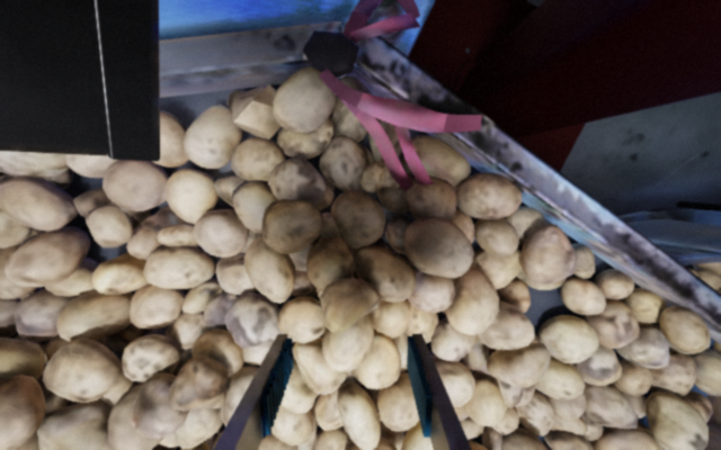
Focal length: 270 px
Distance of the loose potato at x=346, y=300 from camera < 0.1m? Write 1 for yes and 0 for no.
0
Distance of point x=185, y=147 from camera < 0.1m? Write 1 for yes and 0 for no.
0
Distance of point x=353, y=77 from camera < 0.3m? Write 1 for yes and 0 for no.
1
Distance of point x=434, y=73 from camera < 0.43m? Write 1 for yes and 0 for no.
0
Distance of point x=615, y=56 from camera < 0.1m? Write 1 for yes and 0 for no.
0
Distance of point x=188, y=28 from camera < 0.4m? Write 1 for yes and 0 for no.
1
